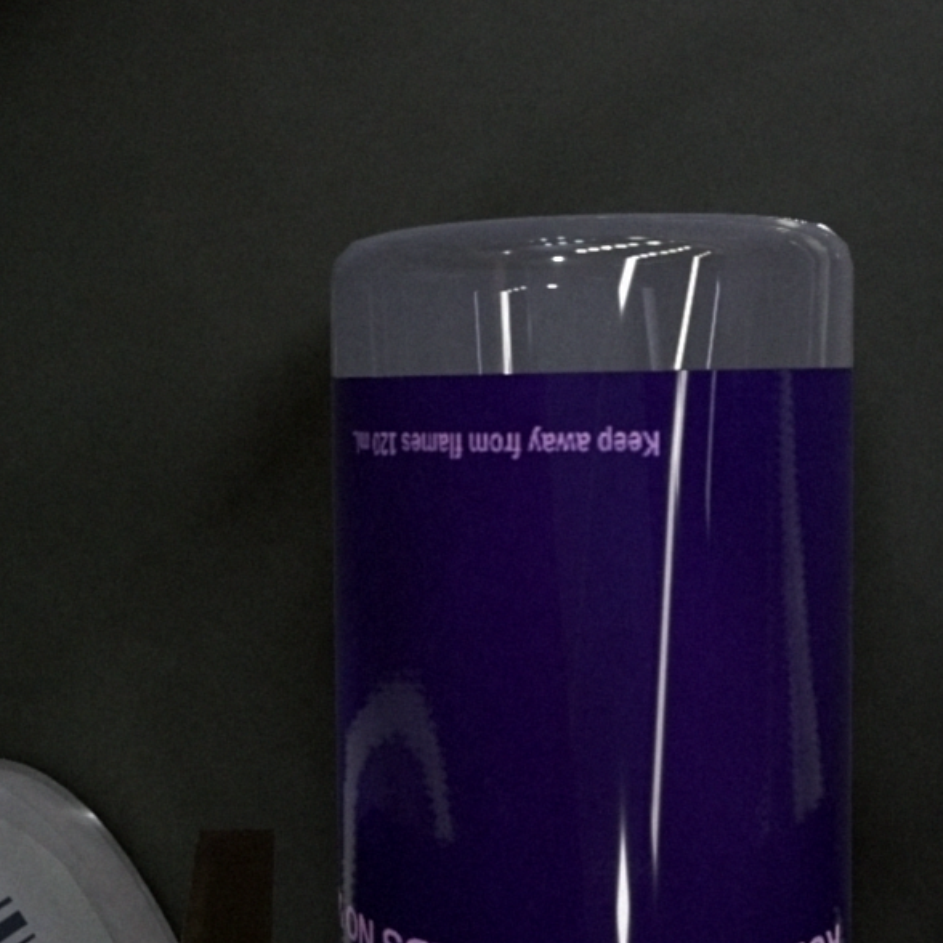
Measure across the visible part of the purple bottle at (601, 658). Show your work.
Actual size: about 4.5 cm
Edges: (335, 658), (851, 658)
Size in pixels = 851 - 335 = 516 px
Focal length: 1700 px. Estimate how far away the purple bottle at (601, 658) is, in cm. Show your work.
Depth = focal length * actual size / size in pixels = 1700 * 4.5 / 516 = 14.8 cm
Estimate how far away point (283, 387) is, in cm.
19.7
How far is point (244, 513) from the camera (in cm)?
20.0
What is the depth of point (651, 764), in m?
0.14
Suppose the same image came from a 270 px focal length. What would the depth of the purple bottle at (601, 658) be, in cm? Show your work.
Depth = focal length * actual size / size in pixels = 270 * 4.5 / 516 = 2.4 cm
